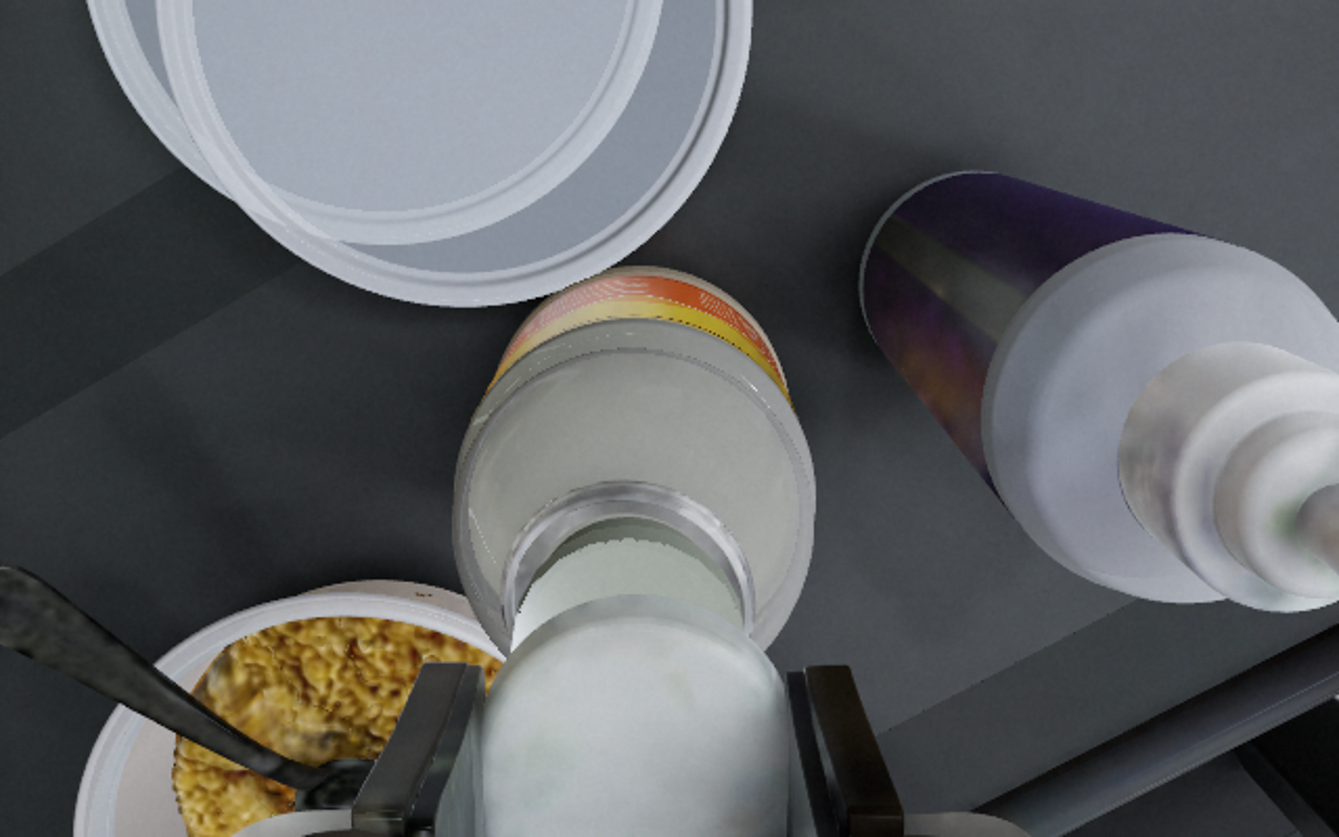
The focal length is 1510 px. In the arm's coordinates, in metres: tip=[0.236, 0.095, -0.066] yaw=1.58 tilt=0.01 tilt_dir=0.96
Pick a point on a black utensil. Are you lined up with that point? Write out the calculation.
Black utensil: pixel (61, 647)
Spot straight below the gripper: (641, 654)
Offset right in the picture: about -0.111 m
Offset up in the picture: about -0.034 m
Picture right, in the arm's axes = (cos(yaw), sin(yaw)) = (cos(1.58), sin(1.58)) = (-0.009, 1.000)
Picture up, in the arm's axes = (-sin(yaw), cos(yaw)) = (-1.000, -0.009)
Move = offset right * picture right + offset up * picture up = -0.111 * (-0.009, 1.000) + (-0.034) * (-1.000, -0.009) = (0.035, -0.111) m
Target = tip + move = (0.236, 0.095) + (0.035, -0.111) = (0.271, -0.016) m
Distance to move = sqrt(0.035^2 + (-0.111)^2) = 0.116 m
Lined up (within 0.02 m)? 0.116 >= 0.02, so no
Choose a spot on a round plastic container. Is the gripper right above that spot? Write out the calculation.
Round plastic container: pixel (434, 612)
Spot straight below the gripper: (641, 654)
Offset right in the picture: about -0.043 m
Offset up in the picture: about -0.033 m, ignoring height (the point only appears above the landing spot because of the viewpoint)
Picture right, in the arm's axes = (cos(yaw), sin(yaw)) = (cos(1.58), sin(1.58)) = (-0.009, 1.000)
Picture up, in the arm's axes = (-sin(yaw), cos(yaw)) = (-1.000, -0.009)
Move = offset right * picture right + offset up * picture up = -0.043 * (-0.009, 1.000) + (-0.033) * (-1.000, -0.009) = (0.033, -0.043) m
Target = tip + move = (0.236, 0.095) + (0.033, -0.043) = (0.269, 0.052) m
Distance to move = sqrt(0.033^2 + (-0.043)^2) = 0.054 m
Lined up (within 0.02 m)? 0.054 >= 0.02, so no
